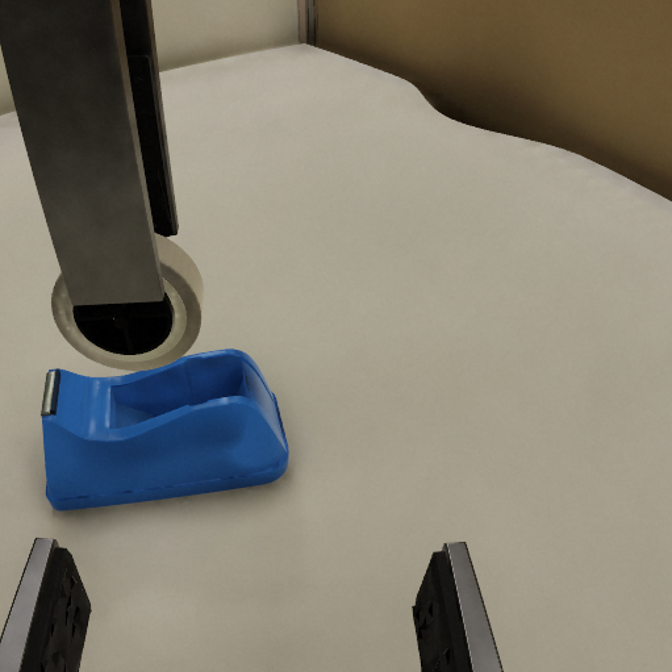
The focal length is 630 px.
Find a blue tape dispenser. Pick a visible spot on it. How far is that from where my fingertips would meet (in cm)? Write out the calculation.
Where the fingertips would meet: pixel (249, 586), depth ~ 11.0 cm
Blue tape dispenser: pixel (180, 451), depth ~ 24.3 cm
Forward = object depth - fingertip depth = 24.3 - 11.0 = 13.3 cm
Right of the fingertips ~ -3.2 cm
Down from the fingertips ~ 0.5 cm
Straight-line distance = sqrt(forward**2 + right**2 + down**2) = sqrt(13.3**2 + (-3.2)**2 + 0.5**2) = 13.7 cm
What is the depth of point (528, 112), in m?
0.573
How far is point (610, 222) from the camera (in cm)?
41.8
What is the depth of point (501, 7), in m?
0.545
